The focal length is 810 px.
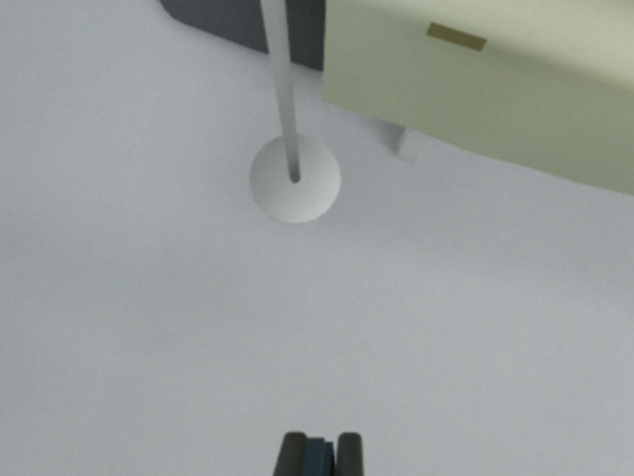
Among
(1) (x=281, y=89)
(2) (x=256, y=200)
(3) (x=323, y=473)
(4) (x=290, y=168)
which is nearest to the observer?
(3) (x=323, y=473)

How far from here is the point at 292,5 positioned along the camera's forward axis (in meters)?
1.274

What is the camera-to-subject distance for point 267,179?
125.6 cm

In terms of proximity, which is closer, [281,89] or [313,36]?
[281,89]

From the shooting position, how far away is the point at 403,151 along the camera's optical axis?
1202mm

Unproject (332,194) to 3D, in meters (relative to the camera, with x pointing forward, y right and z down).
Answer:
(1.255, 0.024, -0.067)

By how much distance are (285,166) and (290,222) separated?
86 millimetres

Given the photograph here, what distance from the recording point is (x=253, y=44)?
126.8 centimetres

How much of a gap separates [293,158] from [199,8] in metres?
0.367

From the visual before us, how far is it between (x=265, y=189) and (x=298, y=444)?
3.699ft

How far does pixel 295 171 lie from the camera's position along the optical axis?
1146 millimetres

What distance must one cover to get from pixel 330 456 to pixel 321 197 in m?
1.125

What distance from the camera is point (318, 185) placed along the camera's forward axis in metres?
1.255

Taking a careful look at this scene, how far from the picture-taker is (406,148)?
3.857ft

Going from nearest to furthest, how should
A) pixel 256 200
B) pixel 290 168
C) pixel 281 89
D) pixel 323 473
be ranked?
pixel 323 473, pixel 281 89, pixel 290 168, pixel 256 200

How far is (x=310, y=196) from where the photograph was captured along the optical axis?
1.254 metres

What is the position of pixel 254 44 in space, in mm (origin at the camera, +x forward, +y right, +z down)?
(1268, -95, -299)

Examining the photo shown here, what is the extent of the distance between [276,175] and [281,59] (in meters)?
0.625

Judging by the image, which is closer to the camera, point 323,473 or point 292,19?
point 323,473

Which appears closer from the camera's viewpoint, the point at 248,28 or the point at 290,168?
the point at 290,168

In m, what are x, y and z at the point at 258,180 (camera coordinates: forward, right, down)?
(1.256, -0.090, -0.088)

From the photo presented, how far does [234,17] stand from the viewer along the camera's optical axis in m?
1.272
